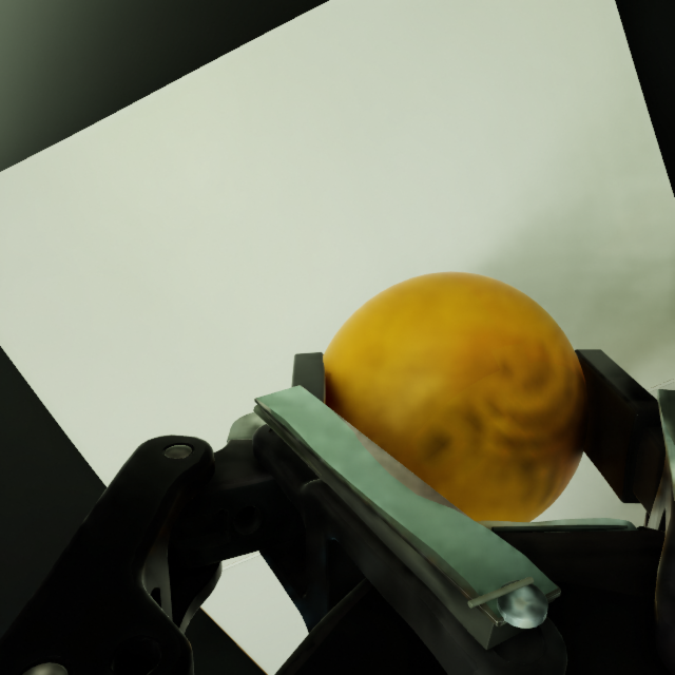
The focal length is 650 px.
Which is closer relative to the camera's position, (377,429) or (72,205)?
(377,429)

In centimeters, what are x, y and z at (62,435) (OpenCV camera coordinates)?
(-12.6, 4.5, 29.8)

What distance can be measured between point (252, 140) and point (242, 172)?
1.1cm

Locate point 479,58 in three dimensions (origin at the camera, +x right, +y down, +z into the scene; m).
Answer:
(0.046, -0.090, 0.211)

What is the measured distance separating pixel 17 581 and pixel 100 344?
6.57 inches

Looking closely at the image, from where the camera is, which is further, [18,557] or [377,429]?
[18,557]

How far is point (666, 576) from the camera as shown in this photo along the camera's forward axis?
79mm

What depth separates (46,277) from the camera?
226mm

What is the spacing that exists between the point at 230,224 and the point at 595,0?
5.46 inches

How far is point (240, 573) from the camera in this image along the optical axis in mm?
281

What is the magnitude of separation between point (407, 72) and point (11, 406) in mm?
221

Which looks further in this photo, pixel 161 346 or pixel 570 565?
pixel 161 346

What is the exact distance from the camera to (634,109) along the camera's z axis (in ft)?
0.72

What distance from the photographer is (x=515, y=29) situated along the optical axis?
21.0cm

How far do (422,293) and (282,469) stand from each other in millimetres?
54

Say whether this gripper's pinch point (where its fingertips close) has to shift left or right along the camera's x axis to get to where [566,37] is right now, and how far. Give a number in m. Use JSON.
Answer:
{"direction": "right", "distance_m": 0.047}

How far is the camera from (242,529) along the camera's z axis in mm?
117

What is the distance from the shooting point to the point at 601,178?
0.744ft

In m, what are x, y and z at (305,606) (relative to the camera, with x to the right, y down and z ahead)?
(-0.005, 0.044, 0.106)

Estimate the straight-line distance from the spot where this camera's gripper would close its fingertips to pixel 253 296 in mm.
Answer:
90

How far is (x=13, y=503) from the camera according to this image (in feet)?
1.02

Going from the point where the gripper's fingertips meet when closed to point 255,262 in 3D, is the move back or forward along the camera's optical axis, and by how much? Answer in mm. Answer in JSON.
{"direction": "forward", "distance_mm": 60}

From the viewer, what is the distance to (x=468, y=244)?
232 mm

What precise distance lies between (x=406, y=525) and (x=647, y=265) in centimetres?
19.4

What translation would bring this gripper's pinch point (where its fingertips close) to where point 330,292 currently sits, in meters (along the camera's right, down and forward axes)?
(-0.030, -0.026, 0.064)

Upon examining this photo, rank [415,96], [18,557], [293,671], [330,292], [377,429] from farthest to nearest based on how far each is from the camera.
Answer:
[18,557] > [330,292] > [415,96] > [377,429] > [293,671]

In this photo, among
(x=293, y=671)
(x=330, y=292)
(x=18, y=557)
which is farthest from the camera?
(x=18, y=557)
